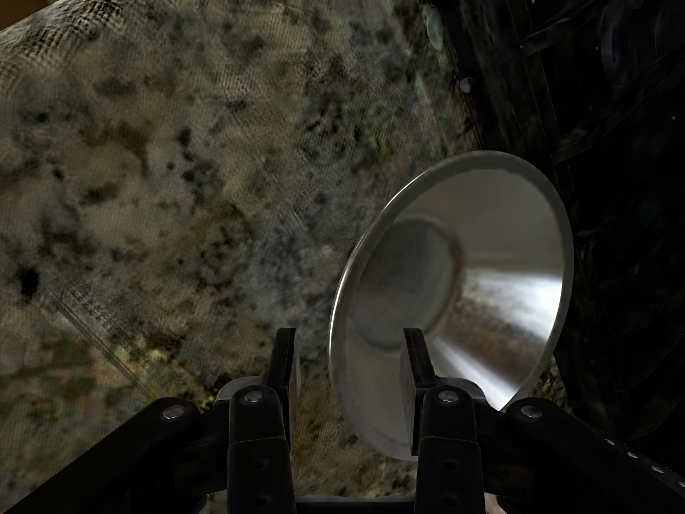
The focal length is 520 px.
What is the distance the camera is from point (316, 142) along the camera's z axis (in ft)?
0.730

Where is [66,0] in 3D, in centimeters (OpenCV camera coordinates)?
(-9.1, -8.4, 17.1)

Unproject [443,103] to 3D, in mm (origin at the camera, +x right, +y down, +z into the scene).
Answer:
(49, -74, 253)

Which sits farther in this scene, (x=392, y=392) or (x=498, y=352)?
(x=498, y=352)

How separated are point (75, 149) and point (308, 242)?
0.324 ft

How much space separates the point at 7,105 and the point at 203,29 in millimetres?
69

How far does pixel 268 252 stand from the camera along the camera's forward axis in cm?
22.4

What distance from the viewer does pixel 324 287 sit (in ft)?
0.797

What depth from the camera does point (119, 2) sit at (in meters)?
0.172

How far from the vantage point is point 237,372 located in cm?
23.0

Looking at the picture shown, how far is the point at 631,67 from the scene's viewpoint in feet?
1.048

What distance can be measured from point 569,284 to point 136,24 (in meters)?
0.221

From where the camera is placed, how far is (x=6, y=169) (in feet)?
0.550

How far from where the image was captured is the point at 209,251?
210 millimetres

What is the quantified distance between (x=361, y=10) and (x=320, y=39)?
2.3cm

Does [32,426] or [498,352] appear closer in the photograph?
[32,426]

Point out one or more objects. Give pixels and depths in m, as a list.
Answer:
- black stove cooktop (517, 57): 0.238 m
